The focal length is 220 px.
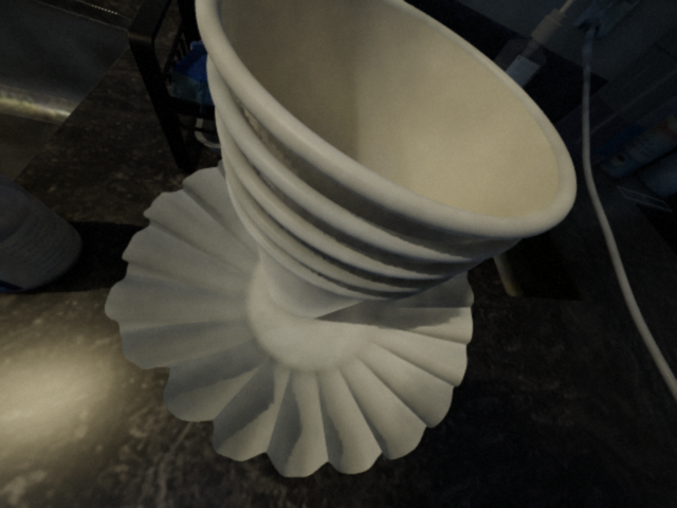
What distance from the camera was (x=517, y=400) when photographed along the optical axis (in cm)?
18.5

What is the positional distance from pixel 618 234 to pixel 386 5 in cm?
55.8

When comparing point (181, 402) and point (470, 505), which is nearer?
point (181, 402)

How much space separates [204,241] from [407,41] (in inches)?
5.27

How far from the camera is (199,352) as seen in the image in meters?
0.102

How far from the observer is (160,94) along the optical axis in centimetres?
13.3

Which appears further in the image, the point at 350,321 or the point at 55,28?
the point at 55,28

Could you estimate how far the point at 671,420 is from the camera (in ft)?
0.744

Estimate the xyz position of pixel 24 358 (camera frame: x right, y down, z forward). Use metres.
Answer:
(-0.158, 0.053, 0.113)

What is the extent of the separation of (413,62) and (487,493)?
0.248 metres

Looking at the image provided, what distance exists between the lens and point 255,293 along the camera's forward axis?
15.8cm

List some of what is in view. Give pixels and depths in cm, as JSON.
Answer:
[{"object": "clear soap bottle", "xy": [523, 69], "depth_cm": 35.3}, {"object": "black wire sponge rack", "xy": [147, 68], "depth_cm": 12.1}, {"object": "white cable", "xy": [619, 275], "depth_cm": 27.0}]

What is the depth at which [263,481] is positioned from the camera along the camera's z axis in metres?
0.119

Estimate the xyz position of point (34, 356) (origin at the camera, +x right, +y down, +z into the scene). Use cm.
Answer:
(-15.5, 5.2, 11.5)

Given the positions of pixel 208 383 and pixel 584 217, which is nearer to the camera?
pixel 208 383

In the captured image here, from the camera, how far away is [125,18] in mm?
253

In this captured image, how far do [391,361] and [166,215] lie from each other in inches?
5.97

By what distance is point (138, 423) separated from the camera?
115 millimetres
